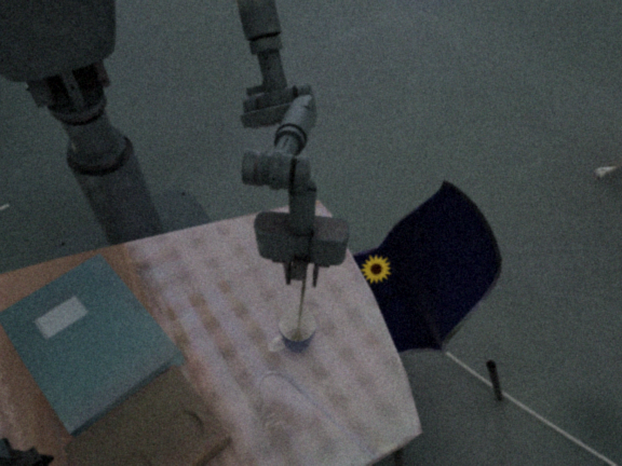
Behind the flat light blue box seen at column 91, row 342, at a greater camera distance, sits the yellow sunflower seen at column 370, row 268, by 0.5 m.
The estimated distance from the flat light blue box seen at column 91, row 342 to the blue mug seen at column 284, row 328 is 0.4 m.
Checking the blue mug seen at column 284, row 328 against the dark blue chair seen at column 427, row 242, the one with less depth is the blue mug.
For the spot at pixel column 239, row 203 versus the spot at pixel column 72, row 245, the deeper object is the spot at pixel column 239, row 203.
